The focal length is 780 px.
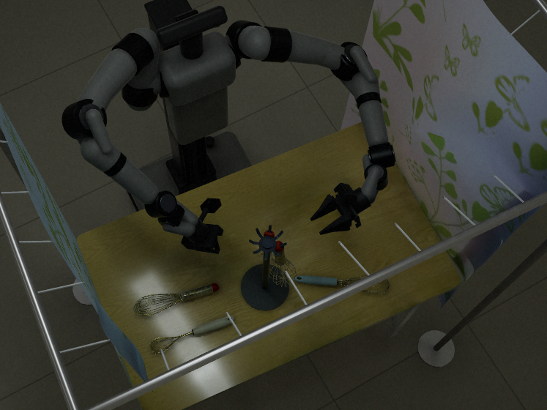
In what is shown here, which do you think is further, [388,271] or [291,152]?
[291,152]

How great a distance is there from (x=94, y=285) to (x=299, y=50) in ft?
2.94

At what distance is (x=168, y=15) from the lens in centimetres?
205.5

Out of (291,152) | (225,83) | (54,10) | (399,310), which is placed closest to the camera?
(225,83)

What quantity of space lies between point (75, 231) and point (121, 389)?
665 mm

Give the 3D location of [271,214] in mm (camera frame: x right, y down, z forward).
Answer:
(-7, 30, 2371)

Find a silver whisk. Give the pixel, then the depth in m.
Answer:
[196, 291], 2.238 m

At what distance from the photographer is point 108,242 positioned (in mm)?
2315

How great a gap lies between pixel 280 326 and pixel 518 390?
1.95 metres

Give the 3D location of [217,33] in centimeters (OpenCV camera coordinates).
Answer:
(-14.5, -44.8, 204.4)

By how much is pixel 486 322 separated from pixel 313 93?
1196 mm

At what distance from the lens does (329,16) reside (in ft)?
11.68

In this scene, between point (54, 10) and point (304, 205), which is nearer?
point (304, 205)

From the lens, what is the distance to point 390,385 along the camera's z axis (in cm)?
292.4

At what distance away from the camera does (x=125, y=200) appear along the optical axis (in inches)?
124.72

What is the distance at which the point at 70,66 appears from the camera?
340.3 cm

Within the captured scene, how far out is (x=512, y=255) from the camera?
3145mm

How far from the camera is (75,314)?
297.6 cm
